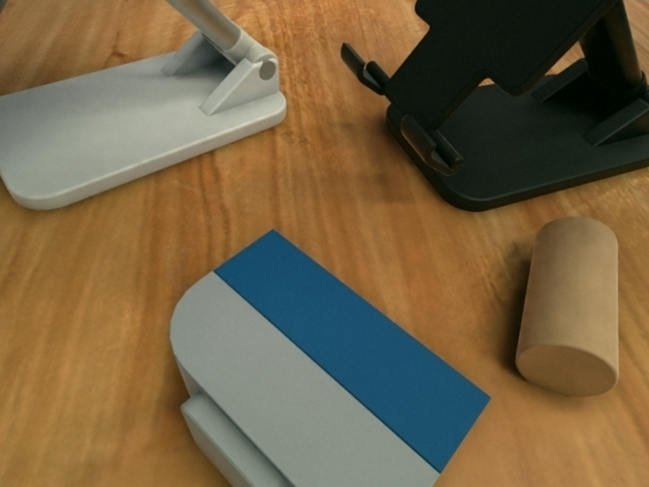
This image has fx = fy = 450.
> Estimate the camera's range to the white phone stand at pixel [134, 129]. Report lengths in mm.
That's 176 mm.
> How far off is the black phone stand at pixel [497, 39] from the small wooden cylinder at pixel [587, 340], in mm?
My estimate is 94 mm.
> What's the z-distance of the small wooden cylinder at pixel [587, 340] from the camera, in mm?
110 mm.
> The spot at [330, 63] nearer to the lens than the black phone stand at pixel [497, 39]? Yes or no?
No
